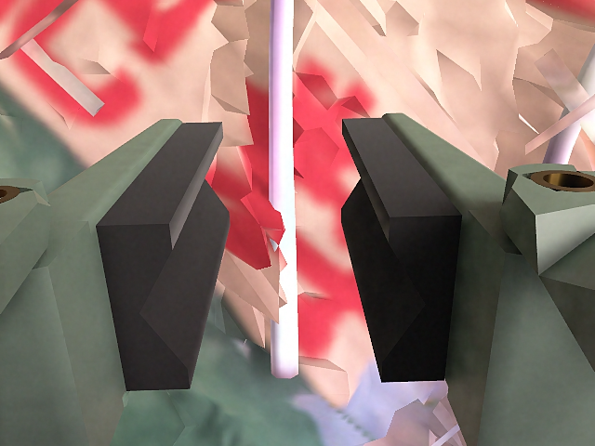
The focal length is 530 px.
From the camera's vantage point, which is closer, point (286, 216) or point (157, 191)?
point (157, 191)

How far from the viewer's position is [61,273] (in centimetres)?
4.6

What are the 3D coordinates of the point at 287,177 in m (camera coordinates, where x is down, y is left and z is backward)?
(-0.011, 0.002, -0.133)

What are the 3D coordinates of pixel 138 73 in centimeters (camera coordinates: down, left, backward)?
(-4.0, 4.2, -14.0)

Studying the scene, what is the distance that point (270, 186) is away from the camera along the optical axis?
135 millimetres

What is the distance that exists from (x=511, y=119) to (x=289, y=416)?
101mm

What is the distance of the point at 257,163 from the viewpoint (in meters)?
0.146

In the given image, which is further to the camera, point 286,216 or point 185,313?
point 286,216

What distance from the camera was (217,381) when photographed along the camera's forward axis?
14.6 centimetres

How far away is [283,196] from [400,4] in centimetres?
6.0

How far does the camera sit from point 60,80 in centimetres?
13.6

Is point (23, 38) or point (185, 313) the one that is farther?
point (23, 38)

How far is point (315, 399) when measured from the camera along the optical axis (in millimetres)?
148

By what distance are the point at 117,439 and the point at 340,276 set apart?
7.5 centimetres

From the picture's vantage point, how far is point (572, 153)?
134 millimetres

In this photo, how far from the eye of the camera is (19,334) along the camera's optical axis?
44mm

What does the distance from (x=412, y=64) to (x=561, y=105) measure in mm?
41
